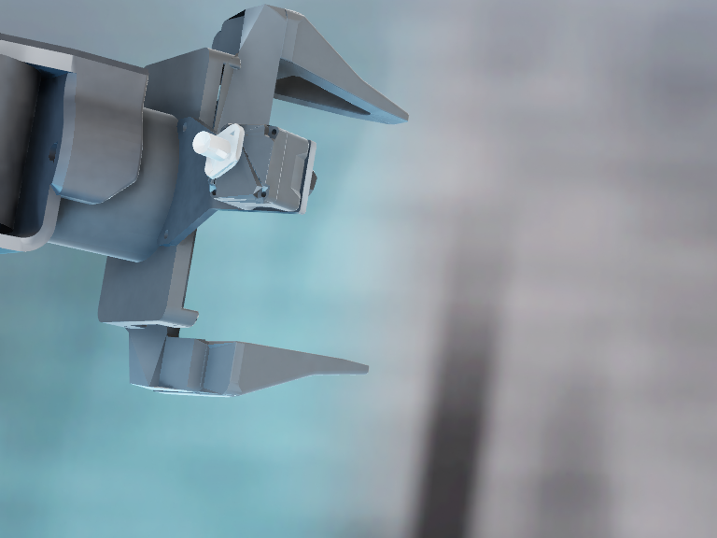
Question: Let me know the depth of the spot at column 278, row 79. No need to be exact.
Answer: The spot at column 278, row 79 sits about 31 inches away.

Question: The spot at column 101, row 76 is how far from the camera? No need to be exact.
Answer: Roughly 27 inches from the viewpoint.

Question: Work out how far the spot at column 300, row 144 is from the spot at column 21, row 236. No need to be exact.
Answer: Approximately 4 inches.

